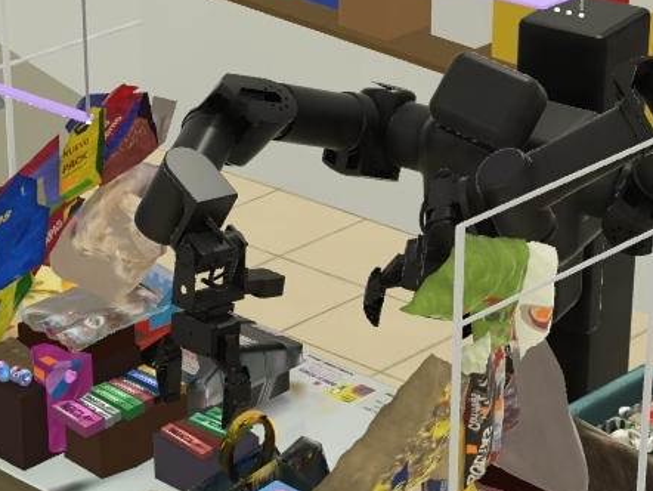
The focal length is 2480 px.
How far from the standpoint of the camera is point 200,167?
328.8 cm

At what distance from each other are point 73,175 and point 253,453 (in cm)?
51.5

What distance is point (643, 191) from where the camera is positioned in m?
3.452

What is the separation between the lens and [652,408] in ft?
11.827

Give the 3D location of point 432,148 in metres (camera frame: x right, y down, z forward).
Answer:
(0.155, -0.142, 3.635)

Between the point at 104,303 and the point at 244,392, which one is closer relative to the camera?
the point at 244,392

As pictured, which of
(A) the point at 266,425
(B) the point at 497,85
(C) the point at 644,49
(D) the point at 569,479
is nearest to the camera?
(D) the point at 569,479

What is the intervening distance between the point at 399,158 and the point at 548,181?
0.557m

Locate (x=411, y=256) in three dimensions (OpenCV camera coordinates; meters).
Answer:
(0.113, 0.015, 3.303)

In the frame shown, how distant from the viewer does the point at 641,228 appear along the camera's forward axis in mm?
3464

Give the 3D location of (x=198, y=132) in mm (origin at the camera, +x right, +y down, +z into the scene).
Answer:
(-175, -155, 3406)

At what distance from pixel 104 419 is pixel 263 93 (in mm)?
510

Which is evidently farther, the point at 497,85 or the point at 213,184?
the point at 497,85

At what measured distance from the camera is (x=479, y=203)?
3255mm

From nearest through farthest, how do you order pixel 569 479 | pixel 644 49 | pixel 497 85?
1. pixel 569 479
2. pixel 497 85
3. pixel 644 49

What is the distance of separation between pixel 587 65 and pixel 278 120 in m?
0.500

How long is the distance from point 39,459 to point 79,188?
38.9 cm

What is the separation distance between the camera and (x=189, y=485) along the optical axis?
11.014 feet

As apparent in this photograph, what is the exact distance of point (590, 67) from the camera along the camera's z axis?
3.667 metres

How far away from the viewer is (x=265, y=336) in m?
3.599

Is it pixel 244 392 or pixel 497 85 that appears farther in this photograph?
pixel 497 85

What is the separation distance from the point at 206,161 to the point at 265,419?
351 mm

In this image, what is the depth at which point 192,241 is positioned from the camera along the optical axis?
3253 mm
